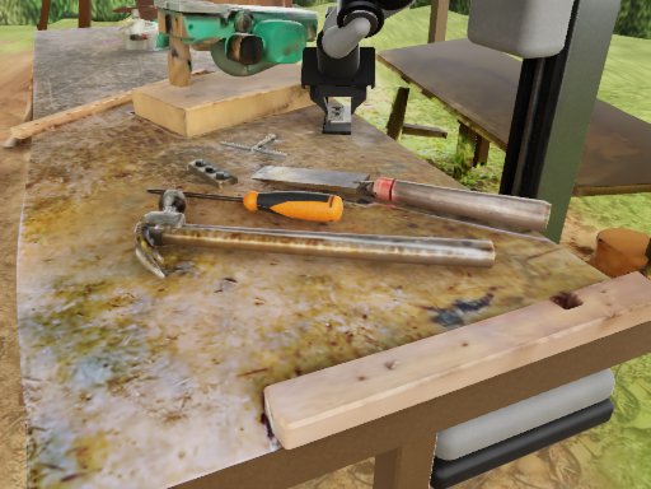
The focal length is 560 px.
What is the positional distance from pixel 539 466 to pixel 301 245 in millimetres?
1012

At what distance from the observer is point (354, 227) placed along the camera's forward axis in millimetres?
592

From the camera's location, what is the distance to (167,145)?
794 millimetres

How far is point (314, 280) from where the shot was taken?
505 mm

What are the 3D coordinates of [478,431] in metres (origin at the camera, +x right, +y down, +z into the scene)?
(0.302, 0.367, 1.101)

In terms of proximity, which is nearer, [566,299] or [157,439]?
[157,439]

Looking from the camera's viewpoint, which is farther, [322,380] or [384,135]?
[384,135]

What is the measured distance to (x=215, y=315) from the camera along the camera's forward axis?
0.461m

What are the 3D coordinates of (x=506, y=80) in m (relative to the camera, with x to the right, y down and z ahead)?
(0.784, -0.707, 2.416)

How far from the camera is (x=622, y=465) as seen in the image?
125.6 centimetres

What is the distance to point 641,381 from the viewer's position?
148.3cm

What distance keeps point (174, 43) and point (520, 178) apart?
71.0cm

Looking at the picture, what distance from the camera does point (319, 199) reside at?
1.908 ft

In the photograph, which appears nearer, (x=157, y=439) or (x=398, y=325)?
(x=157, y=439)

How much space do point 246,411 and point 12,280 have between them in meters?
1.791

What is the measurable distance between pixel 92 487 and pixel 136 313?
163 mm

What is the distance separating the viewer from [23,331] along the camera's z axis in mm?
440
